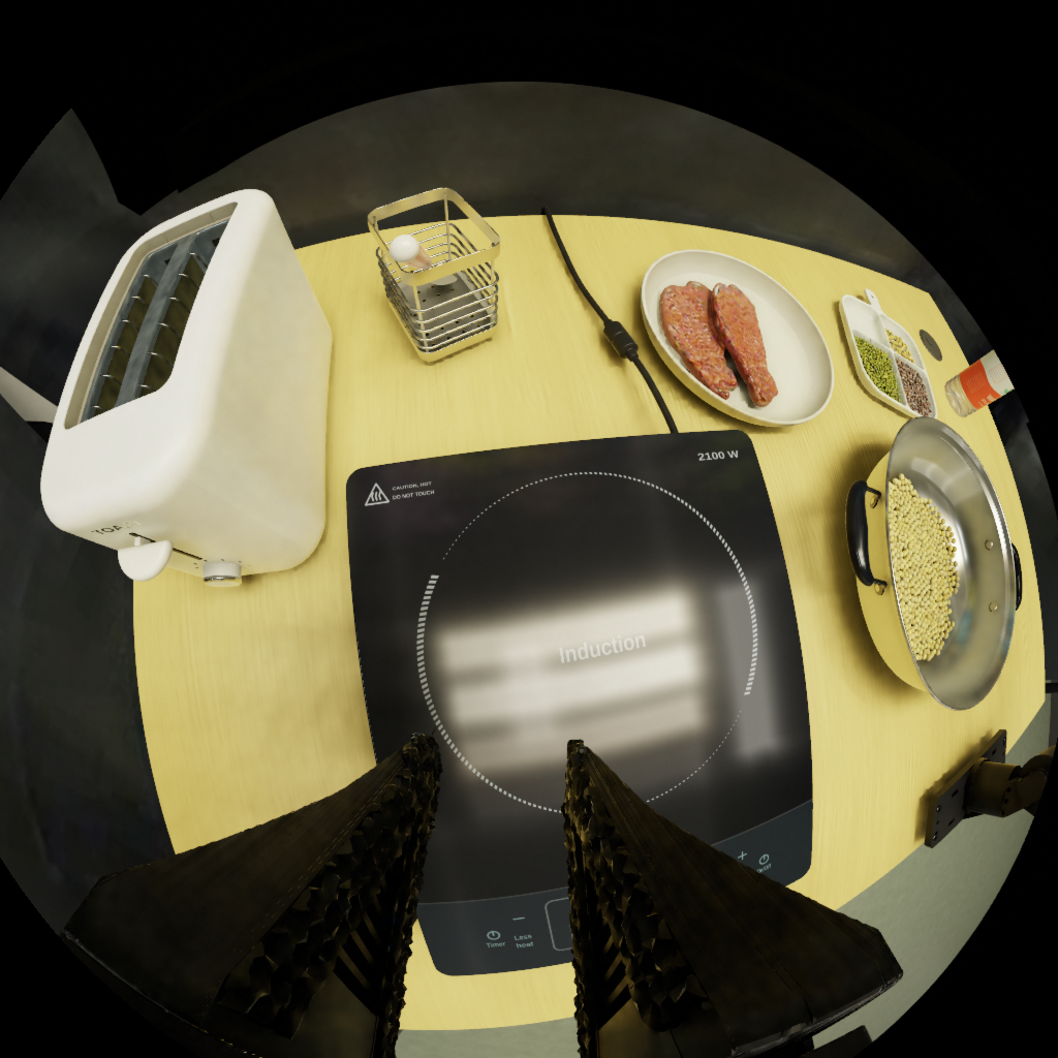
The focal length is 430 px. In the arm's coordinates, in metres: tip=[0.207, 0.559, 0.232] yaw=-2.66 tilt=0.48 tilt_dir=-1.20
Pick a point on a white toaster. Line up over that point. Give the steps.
White toaster: pixel (153, 474)
Going straight down, the gripper lands at: (497, 688)
Error right in the picture ≈ -0.145 m
Error up in the picture ≈ 0.076 m
Picture right, in the arm's axes = (cos(yaw), sin(yaw)) = (cos(-2.66), sin(-2.66)) = (-0.886, -0.463)
Picture up, in the arm's axes = (-sin(yaw), cos(yaw)) = (0.463, -0.886)
Move = error right · picture right + error up · picture up = -0.145 · (-0.886, -0.463) + 0.076 · (0.463, -0.886) = (0.164, 0.000) m
Target = tip + move = (0.207, 0.559) + (0.164, 0.000) = (0.371, 0.559) m
Distance to move = √(0.164² + 0.000²) = 0.164 m
Lined up before moving (within 0.02 m)? 0.164 ≥ 0.02, so no
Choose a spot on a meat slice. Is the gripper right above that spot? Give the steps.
Meat slice: pixel (750, 356)
Going straight down, the gripper lands at: (497, 688)
Error right in the picture ≈ 0.210 m
Error up in the picture ≈ 0.273 m
Picture right, in the arm's axes = (cos(yaw), sin(yaw)) = (cos(-2.66), sin(-2.66)) = (-0.886, -0.463)
Picture up, in the arm's axes = (-sin(yaw), cos(yaw)) = (0.463, -0.886)
Move = error right · picture right + error up · picture up = 0.210 · (-0.886, -0.463) + 0.273 · (0.463, -0.886) = (-0.060, -0.339) m
Target = tip + move = (0.207, 0.559) + (-0.060, -0.339) = (0.147, 0.220) m
Distance to move = √((-0.060)² + (-0.339)²) = 0.344 m
Lined up (within 0.02 m)? 0.344 ≥ 0.02, so no
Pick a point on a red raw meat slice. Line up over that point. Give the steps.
Red raw meat slice: pixel (696, 324)
Going straight down, the gripper lands at: (497, 688)
Error right in the picture ≈ 0.162 m
Error up in the picture ≈ 0.303 m
Picture right, in the arm's axes = (cos(yaw), sin(yaw)) = (cos(-2.66), sin(-2.66)) = (-0.886, -0.463)
Picture up, in the arm's axes = (-sin(yaw), cos(yaw)) = (0.463, -0.886)
Move = error right · picture right + error up · picture up = 0.162 · (-0.886, -0.463) + 0.303 · (0.463, -0.886) = (-0.003, -0.343) m
Target = tip + move = (0.207, 0.559) + (-0.003, -0.343) = (0.204, 0.216) m
Distance to move = √((-0.003)² + (-0.343)²) = 0.343 m
Lined up before moving (within 0.02 m)? 0.343 ≥ 0.02, so no
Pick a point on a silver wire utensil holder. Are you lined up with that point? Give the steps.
Silver wire utensil holder: pixel (412, 302)
Going straight down, the gripper lands at: (497, 688)
Error right in the picture ≈ -0.096 m
Error up in the picture ≈ 0.303 m
Picture right, in the arm's axes = (cos(yaw), sin(yaw)) = (cos(-2.66), sin(-2.66)) = (-0.886, -0.463)
Picture up, in the arm's axes = (-sin(yaw), cos(yaw)) = (0.463, -0.886)
Move = error right · picture right + error up · picture up = -0.096 · (-0.886, -0.463) + 0.303 · (0.463, -0.886) = (0.225, -0.224) m
Target = tip + move = (0.207, 0.559) + (0.225, -0.224) = (0.432, 0.335) m
Distance to move = √(0.225² + (-0.224)²) = 0.317 m
Lined up (within 0.02 m)? 0.317 ≥ 0.02, so no
